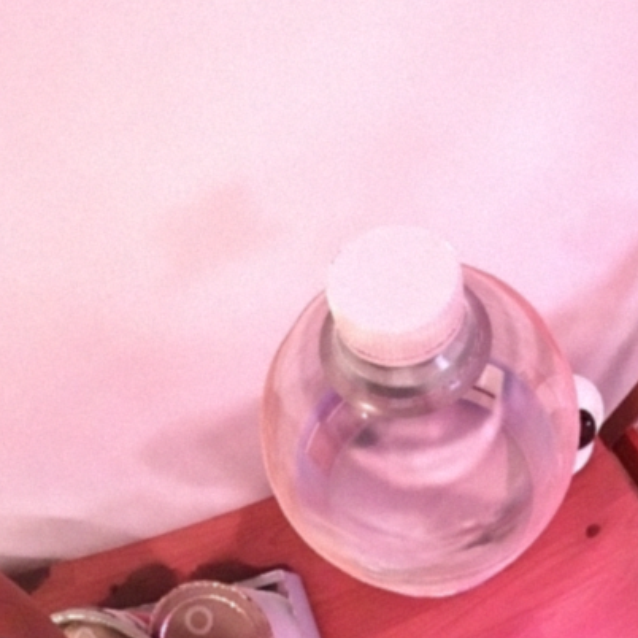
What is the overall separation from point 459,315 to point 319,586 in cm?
36.4

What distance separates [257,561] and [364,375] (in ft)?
1.18

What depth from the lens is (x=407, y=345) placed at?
0.13 meters

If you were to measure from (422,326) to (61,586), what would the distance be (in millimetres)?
534

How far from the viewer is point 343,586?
40.5cm

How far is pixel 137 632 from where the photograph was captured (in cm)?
29.8

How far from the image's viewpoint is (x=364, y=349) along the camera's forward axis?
0.14 metres

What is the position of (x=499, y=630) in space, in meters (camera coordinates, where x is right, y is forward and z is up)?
(0.148, 0.351, -0.264)

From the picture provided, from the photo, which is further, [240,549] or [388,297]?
[240,549]

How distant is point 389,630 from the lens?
1.226 feet

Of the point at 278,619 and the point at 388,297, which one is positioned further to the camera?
the point at 278,619

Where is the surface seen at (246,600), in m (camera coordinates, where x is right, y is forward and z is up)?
(-0.049, 0.310, -0.195)

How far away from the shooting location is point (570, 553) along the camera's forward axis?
14.54 inches

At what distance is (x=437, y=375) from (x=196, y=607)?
278 mm

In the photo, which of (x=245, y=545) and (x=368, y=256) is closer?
(x=368, y=256)

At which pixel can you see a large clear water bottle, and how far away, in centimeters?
(491, 443), 15.0 centimeters

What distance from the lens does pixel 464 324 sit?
0.500 ft

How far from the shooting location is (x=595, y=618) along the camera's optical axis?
331mm
